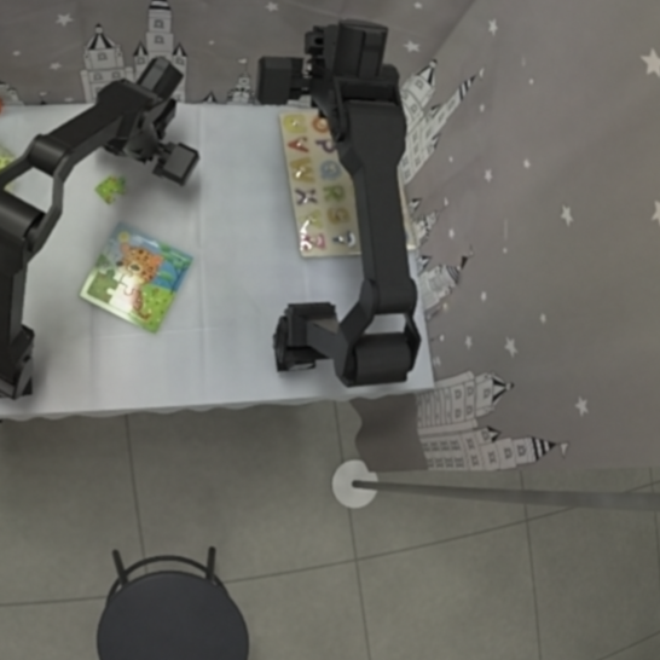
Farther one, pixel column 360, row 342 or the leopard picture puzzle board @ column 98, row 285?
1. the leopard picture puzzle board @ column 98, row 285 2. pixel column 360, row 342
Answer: 1
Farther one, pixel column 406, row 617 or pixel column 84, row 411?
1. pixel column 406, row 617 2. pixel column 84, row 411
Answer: 1
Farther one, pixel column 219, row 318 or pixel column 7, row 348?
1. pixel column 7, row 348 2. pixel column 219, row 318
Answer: 2
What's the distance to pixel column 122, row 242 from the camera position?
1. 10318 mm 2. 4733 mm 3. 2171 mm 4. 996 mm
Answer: 4
